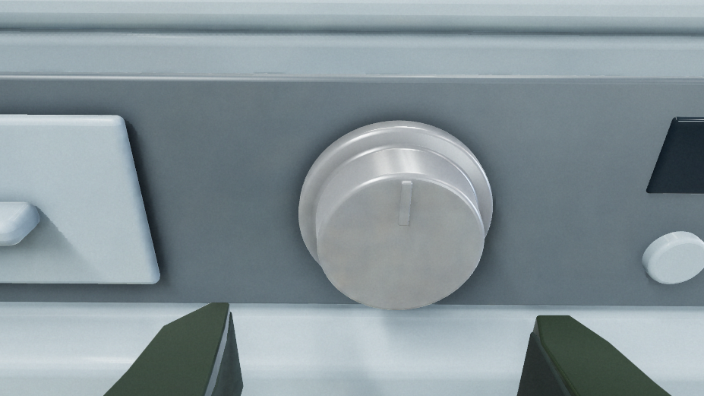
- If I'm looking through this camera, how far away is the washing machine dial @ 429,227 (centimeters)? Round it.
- 11 centimeters
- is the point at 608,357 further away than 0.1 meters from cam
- No
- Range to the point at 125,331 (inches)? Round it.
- 6 inches
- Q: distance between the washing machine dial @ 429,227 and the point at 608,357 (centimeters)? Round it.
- 4 centimeters
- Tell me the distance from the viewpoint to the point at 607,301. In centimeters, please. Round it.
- 14 centimeters
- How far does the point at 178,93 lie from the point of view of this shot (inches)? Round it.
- 4 inches
